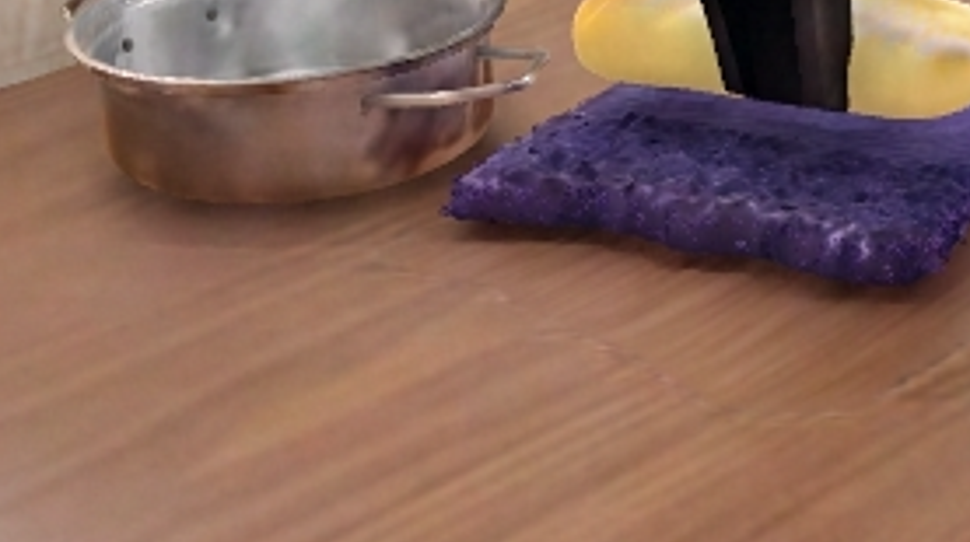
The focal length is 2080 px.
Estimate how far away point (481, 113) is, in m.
0.487
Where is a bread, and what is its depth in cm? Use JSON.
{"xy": [912, 57], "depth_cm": 40.9}
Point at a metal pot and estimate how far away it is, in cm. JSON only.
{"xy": [208, 92], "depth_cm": 44.8}
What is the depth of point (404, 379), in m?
0.385
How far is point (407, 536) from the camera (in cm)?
33.5
